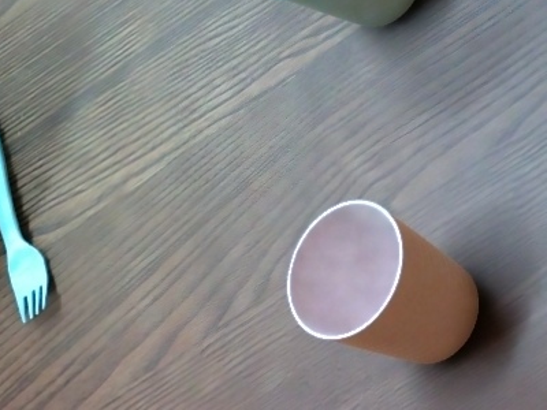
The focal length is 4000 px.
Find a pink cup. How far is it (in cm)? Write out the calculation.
Location: (421, 320)
Opposite edges: (293, 255), (478, 306)
Size in pixels = √((478 − 293)² + (306 − 255)²) = 192 px
True size ≈ 10.1 cm
Distance from the camera = focal length × true size / size in pixels = 4000 × 10.1 / 192 = 210.4 cm
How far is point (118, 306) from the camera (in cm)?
230.7
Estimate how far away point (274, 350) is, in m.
2.213
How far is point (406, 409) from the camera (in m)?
2.134
